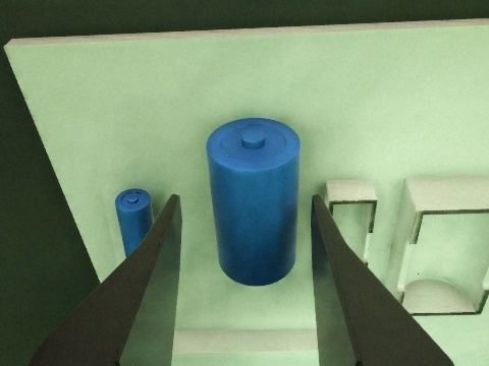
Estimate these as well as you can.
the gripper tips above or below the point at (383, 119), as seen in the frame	below
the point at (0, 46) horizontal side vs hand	left
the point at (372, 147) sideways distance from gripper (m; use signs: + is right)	0.05
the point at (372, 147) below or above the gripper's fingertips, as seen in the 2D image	above
